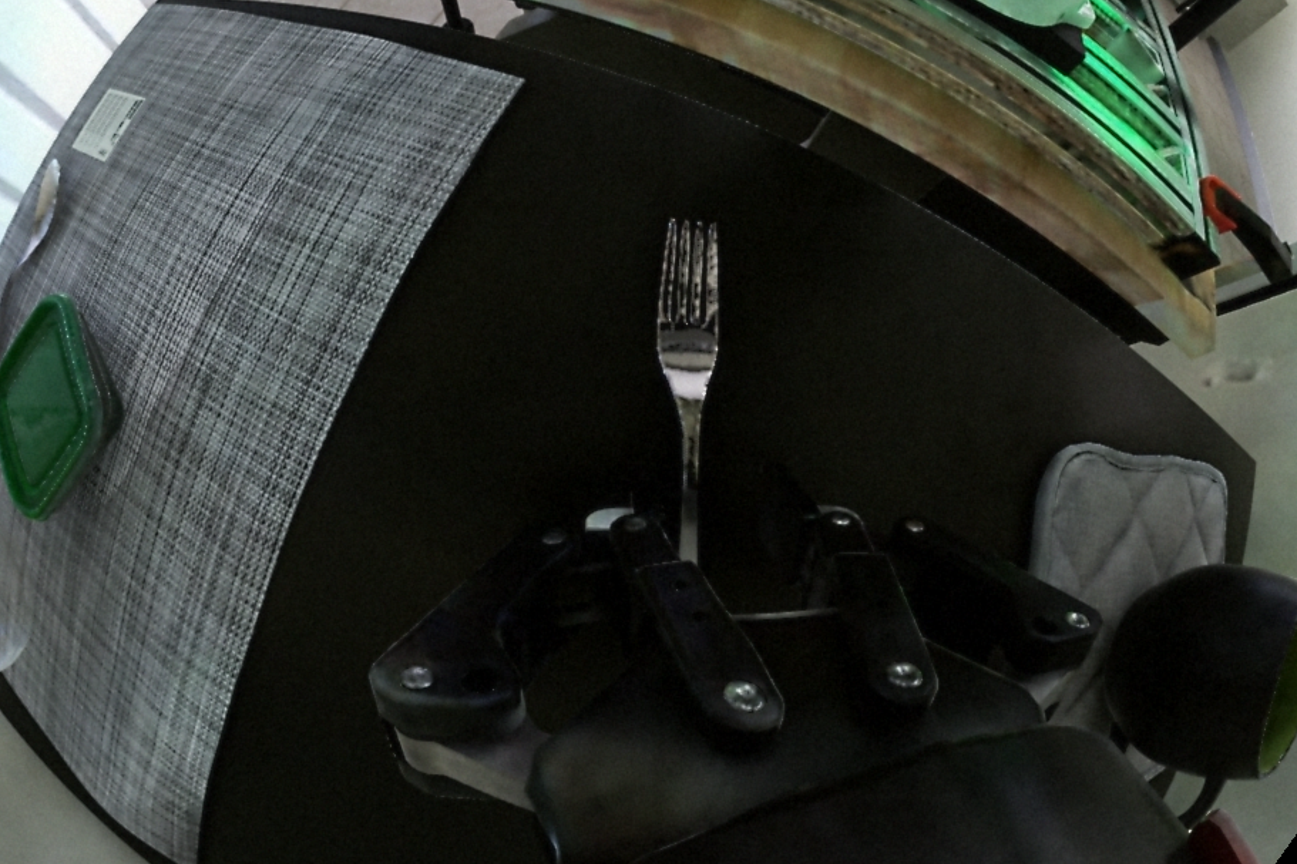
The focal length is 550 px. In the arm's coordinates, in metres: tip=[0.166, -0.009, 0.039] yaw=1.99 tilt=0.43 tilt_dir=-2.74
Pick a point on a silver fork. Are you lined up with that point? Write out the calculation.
Silver fork: pixel (684, 377)
Spot straight below the gripper: (695, 489)
Offset right in the image ≈ -0.003 m
Offset up in the image ≈ 0.040 m
Image right, in the arm's axes = (cos(yaw), sin(yaw)) = (cos(1.99), sin(1.99)) = (-0.407, 0.913)
Image up, in the arm's axes = (-sin(yaw), cos(yaw)) = (-0.913, -0.407)
Move = offset right · image right + offset up · image up = -0.003 · (-0.407, 0.913) + 0.040 · (-0.913, -0.407) = (-0.035, -0.019) m
Target = tip + move = (0.166, -0.009) + (-0.035, -0.019) = (0.131, -0.028) m
Length of the move = √((-0.035)² + (-0.019)²) = 0.040 m
Lined up (within 0.02 m)? 0.040 ≥ 0.02, so no
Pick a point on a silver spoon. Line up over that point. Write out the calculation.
Silver spoon: pixel (44, 204)
Spot straight below the gripper: (695, 489)
Offset right in the image ≈ -0.392 m
Offset up in the image ≈ 0.142 m
Image right, in the arm's axes = (cos(yaw), sin(yaw)) = (cos(1.99), sin(1.99)) = (-0.407, 0.913)
Image up, in the arm's axes = (-sin(yaw), cos(yaw)) = (-0.913, -0.407)
Move = offset right · image right + offset up · image up = -0.392 · (-0.407, 0.913) + 0.142 · (-0.913, -0.407) = (0.030, -0.416) m
Target = tip + move = (0.166, -0.009) + (0.030, -0.416) = (0.196, -0.425) m
Length of the move = √(0.030² + (-0.416)²) = 0.417 m
Lined up to begin with (within 0.02 m)? 0.417 ≥ 0.02, so no
